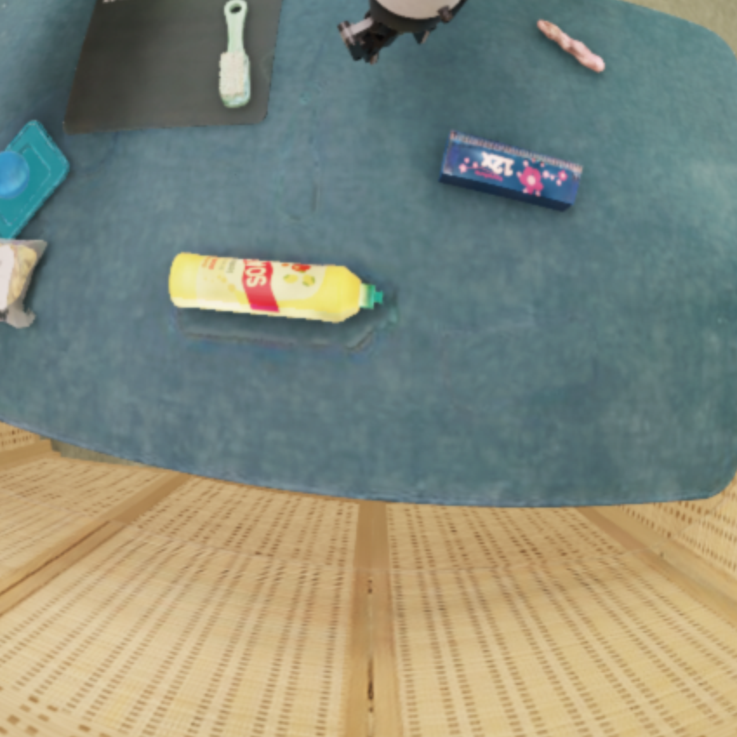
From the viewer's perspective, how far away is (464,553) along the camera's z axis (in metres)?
0.912

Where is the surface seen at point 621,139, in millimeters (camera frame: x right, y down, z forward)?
(324, -280, 556)

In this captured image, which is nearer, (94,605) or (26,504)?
(94,605)

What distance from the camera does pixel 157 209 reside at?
1.856ft

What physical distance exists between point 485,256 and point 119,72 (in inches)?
21.21

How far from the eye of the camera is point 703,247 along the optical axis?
563mm

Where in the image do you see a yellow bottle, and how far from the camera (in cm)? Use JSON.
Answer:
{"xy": [289, 280], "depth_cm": 51.2}

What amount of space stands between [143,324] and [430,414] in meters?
0.346

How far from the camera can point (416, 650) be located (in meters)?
0.609

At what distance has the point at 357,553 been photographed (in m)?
0.940

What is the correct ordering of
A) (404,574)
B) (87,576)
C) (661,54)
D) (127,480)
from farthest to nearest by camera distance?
(127,480)
(404,574)
(87,576)
(661,54)

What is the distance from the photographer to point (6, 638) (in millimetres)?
449

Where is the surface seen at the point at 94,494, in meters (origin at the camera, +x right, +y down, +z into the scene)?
(-0.590, 0.300, 1.011)

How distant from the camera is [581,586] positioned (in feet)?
2.325

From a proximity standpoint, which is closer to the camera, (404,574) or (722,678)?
(722,678)

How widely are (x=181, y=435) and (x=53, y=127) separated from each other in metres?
0.444

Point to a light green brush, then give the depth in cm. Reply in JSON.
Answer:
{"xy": [232, 98], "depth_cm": 54.5}

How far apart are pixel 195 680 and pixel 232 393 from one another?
34.0cm

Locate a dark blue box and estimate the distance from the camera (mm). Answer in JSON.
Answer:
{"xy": [508, 165], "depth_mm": 525}

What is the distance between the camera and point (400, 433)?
22.71 inches
